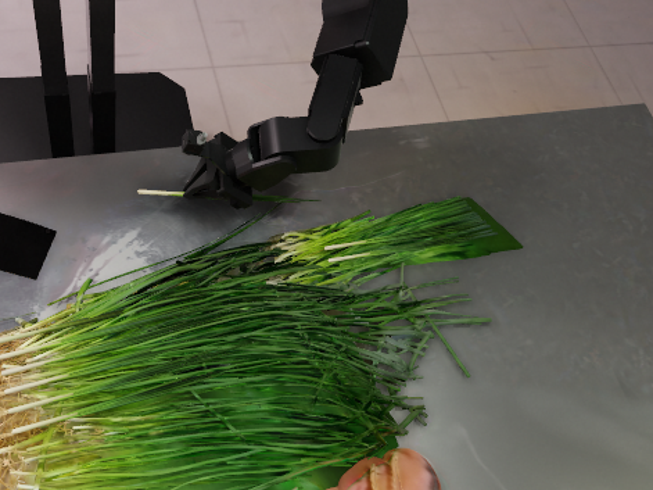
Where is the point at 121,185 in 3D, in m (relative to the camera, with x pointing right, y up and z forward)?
(-0.335, 0.097, 1.083)

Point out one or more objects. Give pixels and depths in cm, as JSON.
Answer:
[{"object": "green onion", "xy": [143, 356], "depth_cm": 86.2}]

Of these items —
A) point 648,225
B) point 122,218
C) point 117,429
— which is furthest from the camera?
point 648,225

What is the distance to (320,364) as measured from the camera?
974mm

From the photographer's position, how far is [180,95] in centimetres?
188.2

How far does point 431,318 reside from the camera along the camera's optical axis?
3.722ft

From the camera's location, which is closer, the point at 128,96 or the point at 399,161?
the point at 399,161

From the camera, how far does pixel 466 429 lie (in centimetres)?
106.3

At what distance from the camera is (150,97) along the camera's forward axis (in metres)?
1.849

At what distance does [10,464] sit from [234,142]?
523 mm

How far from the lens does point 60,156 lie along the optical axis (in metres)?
1.556

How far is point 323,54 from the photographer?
3.221 feet

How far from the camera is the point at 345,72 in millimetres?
953

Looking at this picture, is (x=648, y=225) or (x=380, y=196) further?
(x=648, y=225)

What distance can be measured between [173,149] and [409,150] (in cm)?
44.1

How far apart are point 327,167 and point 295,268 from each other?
18.8cm

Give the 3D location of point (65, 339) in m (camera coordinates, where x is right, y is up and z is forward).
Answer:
(-0.337, -0.122, 0.857)

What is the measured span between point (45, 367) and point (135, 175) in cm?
37.7
